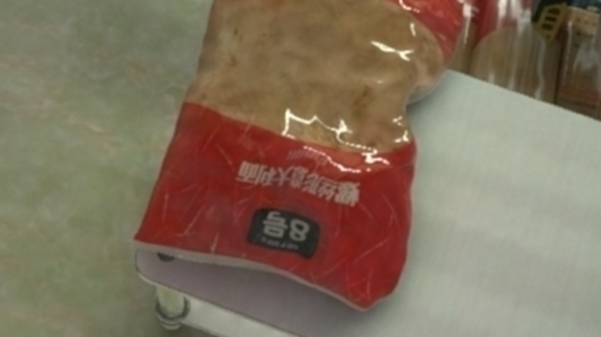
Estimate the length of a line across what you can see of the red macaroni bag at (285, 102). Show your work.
Real span ≈ 14.2 cm
Edges: (195, 72), (418, 147)
Span in pixels = √((418 − 195)² + (147 − 72)²) = 235 px
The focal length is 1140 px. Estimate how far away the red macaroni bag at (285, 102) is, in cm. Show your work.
Distance = focal length × real span ÷ span in pixels = 1140 × 14.2 ÷ 235 = 68.9 cm
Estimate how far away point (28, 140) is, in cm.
109.2
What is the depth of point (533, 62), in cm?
105.5
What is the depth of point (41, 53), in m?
1.11
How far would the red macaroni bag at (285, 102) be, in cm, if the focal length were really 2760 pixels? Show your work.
Distance = focal length × real span ÷ span in pixels = 2760 × 14.2 ÷ 235 = 166.8 cm
